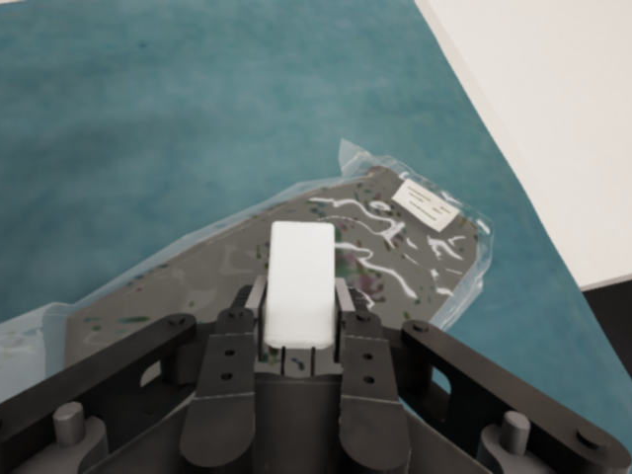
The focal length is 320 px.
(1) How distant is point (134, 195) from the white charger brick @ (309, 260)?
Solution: 0.157 m.
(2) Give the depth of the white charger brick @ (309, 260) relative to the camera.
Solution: 0.133 m.
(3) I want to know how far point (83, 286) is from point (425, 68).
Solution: 0.309 m.
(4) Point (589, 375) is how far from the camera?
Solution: 0.200 m.
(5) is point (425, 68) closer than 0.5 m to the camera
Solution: Yes.
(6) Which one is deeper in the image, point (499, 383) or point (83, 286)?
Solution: Point (83, 286).
